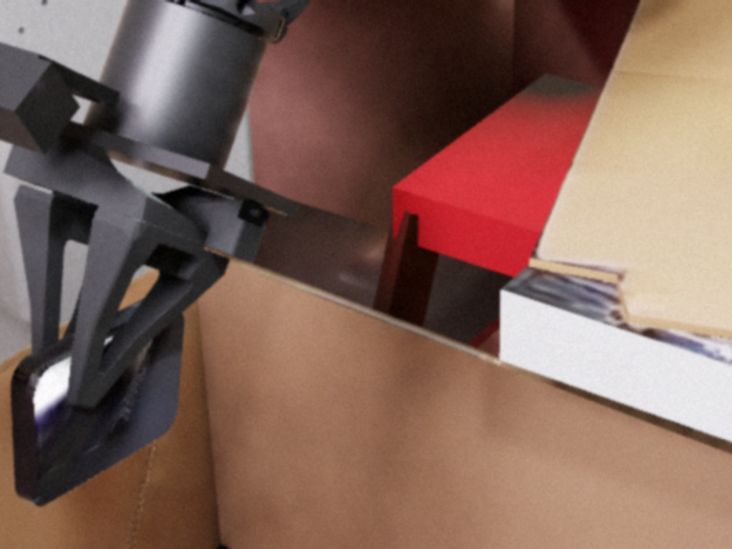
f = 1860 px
Query: In terms of distance to the camera, which is greater: pixel 411,497 or pixel 688,294?
Result: pixel 411,497
Query: How far is pixel 688,294 to pixel 143,454? Measure in centimetres. Just the number.
Result: 36.3
Query: does pixel 661,257 sit closer to the lens than pixel 143,454 does
Write 1 for yes and 0 for no.
Result: 1
Query: How far off is pixel 729,531 from whoever took this picture? Measure in centimetres. Just the number.
Result: 89.3
Query: which one is more distant pixel 512,151 or pixel 197,95
Result: pixel 512,151
Query: Tell me the distance between pixel 661,257 and pixel 729,531. Measure in centimetres. Just the number.
Result: 14.0
